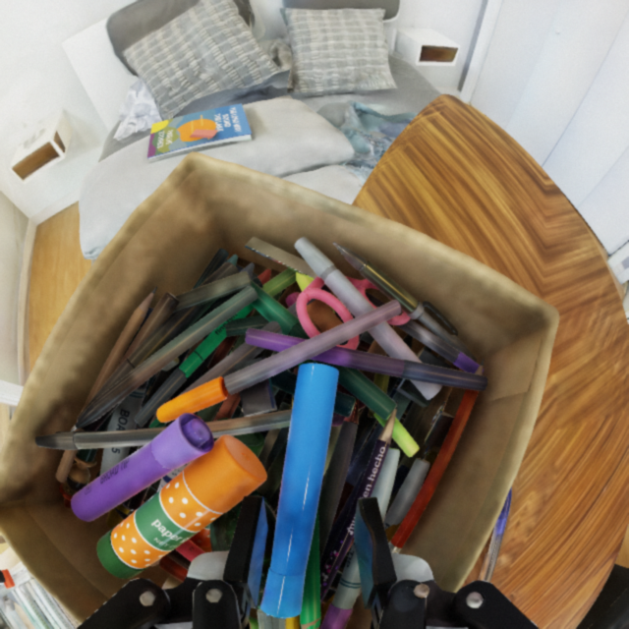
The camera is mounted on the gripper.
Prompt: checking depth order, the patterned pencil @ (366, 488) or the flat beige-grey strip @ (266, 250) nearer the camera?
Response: patterned pencil

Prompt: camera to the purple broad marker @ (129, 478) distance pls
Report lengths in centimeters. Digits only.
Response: 11.1

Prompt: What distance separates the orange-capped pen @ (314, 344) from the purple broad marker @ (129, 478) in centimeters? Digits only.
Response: 10.5

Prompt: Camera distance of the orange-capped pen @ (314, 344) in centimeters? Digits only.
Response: 13.6

